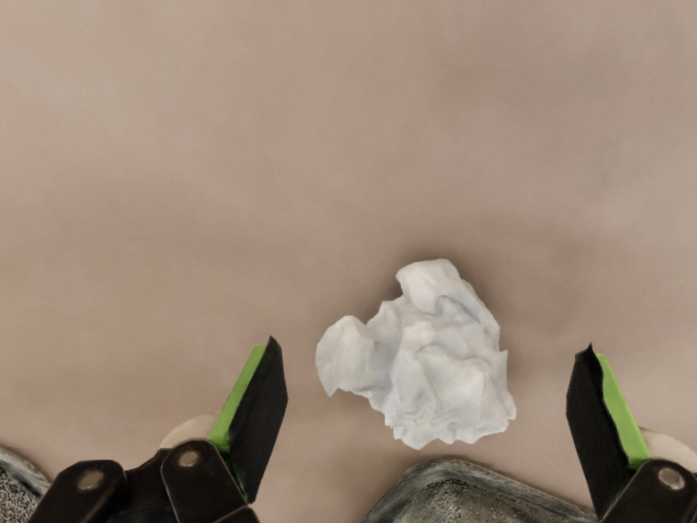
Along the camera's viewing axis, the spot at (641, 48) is 12.5 cm out.
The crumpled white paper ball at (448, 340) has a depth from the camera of 13.9 cm.
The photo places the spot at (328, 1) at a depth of 13.4 cm.
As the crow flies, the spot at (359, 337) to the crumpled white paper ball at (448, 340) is 2.7 cm.
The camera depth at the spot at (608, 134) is 13.7 cm.
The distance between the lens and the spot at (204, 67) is 14.9 cm.
